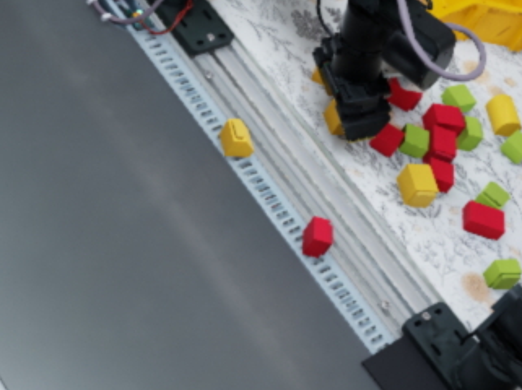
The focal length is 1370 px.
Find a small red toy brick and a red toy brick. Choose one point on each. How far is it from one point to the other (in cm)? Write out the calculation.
Small red toy brick: pixel (316, 244), depth ≈ 150.4 cm
Red toy brick: pixel (452, 116), depth ≈ 172.6 cm
Offset across the image ≈ 21.8 cm
Depth offset = 172.6 - 150.4 = 22.2 cm
Total distance = √(offset across the image² + depth offset²) = √(21.8² + 22.2²) = 31.1 cm
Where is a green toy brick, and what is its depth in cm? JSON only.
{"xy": [500, 199], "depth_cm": 167.6}
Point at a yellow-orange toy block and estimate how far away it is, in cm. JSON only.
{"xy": [504, 114], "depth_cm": 177.8}
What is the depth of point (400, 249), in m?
1.595
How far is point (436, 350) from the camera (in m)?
1.501
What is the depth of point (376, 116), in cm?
158.5
